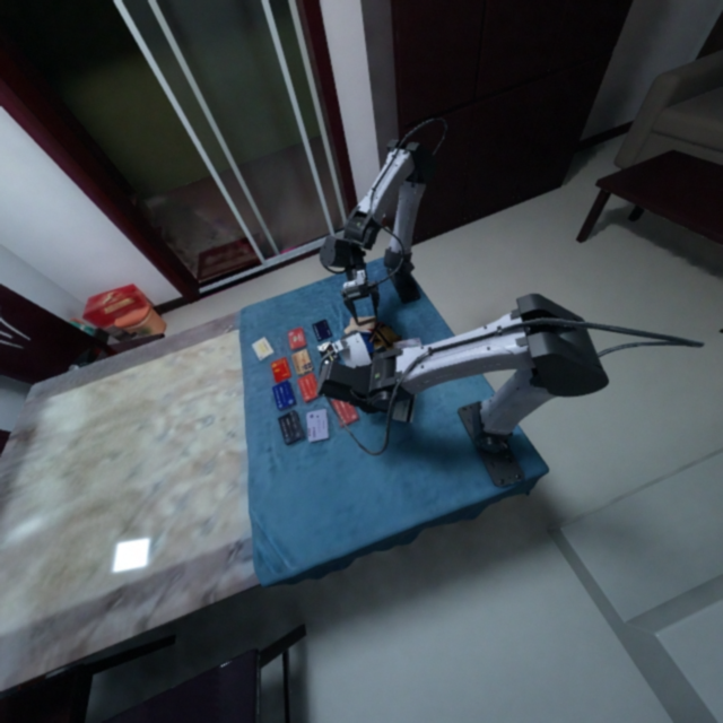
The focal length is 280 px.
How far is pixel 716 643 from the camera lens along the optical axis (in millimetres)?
755

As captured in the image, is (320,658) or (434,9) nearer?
(320,658)

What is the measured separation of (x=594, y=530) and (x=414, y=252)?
2.06 metres

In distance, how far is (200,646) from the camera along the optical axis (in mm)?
1178

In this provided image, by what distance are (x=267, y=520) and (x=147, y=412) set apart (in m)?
0.59

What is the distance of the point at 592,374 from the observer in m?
0.32

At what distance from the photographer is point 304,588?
48.18 inches

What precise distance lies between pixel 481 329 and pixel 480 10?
207.1 centimetres

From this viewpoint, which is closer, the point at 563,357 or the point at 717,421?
the point at 563,357

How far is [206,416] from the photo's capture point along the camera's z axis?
887 millimetres

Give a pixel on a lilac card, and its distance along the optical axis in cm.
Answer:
[319, 432], 76.6 cm

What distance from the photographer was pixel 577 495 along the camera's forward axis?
122.7 centimetres

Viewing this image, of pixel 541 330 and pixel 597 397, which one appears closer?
pixel 541 330

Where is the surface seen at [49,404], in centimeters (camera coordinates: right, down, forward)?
(-116.5, 16.2, 104.4)

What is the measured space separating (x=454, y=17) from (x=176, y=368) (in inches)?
83.67

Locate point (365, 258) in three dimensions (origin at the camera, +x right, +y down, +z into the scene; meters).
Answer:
(0.034, -0.893, 2.417)

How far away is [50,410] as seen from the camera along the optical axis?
3.368 feet

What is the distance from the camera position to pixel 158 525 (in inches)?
28.58
